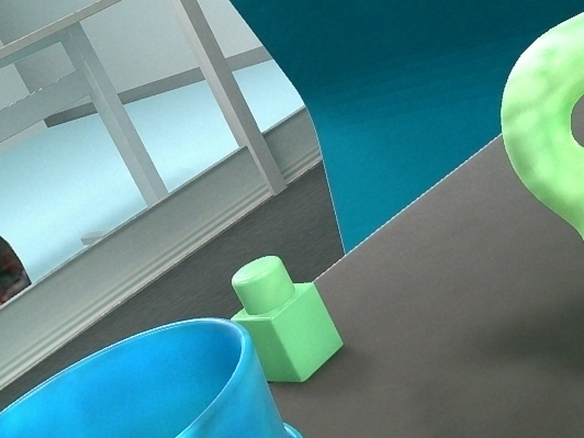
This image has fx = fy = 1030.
(1) What's the camera depth reading for the spot at <227, 340>?
Solution: ~9.1in
(2) What's the camera depth reading for the spot at <577, 71>?
Solution: ~12.6in
(3) What's the camera depth reading for the spot at <13, 416>?
Solution: ~9.6in
(4) What's the camera depth reading for the spot at <573, 94>?
Solution: ~12.8in
(5) What's the camera depth reading for the spot at <521, 89>?
Solution: ~12.9in
(6) What's the camera depth reading for the spot at <265, 367>?
Solution: ~18.9in
(7) Distance, the spot at <577, 71> to the spot at <13, 416>?
Solution: ~7.7in
(8) For this image, determine the depth of the spot at <203, 426>.
Solution: ~7.4in
